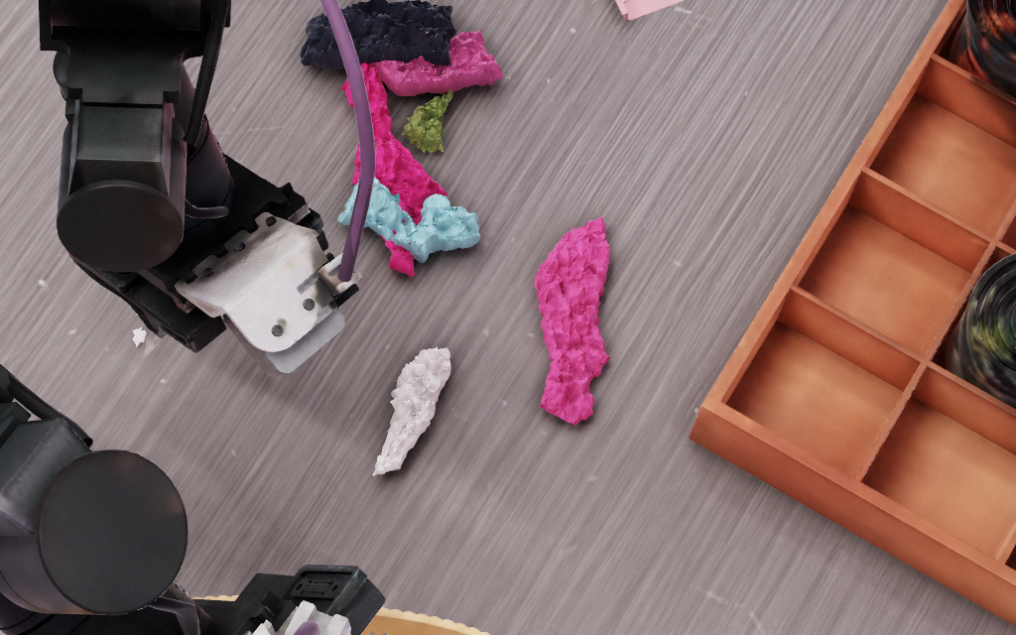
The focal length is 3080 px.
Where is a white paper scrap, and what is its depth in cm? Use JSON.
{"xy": [437, 368], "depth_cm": 165.2}
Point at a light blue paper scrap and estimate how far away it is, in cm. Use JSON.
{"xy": [445, 223], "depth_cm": 168.1}
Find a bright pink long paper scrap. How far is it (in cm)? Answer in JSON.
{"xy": [576, 358], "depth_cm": 166.1}
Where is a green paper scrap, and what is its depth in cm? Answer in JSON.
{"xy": [426, 130], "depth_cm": 171.7}
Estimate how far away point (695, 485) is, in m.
1.653
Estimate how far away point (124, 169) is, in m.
1.342
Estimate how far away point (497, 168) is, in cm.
172.0
